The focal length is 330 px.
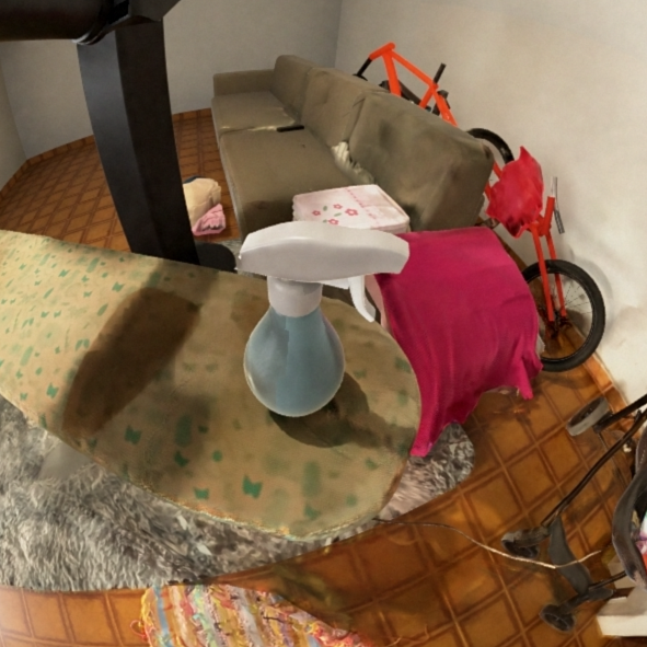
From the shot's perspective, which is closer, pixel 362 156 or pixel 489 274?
pixel 489 274

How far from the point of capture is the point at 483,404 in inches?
45.37

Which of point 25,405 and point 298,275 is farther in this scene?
point 25,405

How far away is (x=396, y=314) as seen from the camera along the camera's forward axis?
0.758 m

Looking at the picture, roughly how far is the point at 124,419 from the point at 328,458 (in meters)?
0.192

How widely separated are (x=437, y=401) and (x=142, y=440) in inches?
27.67

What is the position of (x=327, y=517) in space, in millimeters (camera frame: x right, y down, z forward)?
(3, 152, 227)

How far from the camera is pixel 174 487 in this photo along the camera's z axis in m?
0.228

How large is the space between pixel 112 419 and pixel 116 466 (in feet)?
0.152

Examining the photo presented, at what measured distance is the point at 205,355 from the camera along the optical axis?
0.311m

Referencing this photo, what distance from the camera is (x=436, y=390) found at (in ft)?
2.546

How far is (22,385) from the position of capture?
25.8cm

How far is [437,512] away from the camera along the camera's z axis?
2.936ft

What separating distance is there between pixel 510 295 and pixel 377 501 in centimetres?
82.8

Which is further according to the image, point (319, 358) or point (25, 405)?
point (25, 405)

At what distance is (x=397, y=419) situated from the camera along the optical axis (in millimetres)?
284

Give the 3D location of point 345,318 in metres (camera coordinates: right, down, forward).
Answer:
(0.024, -0.006, 0.353)

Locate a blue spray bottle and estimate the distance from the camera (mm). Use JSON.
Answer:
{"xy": [300, 383], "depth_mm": 220}
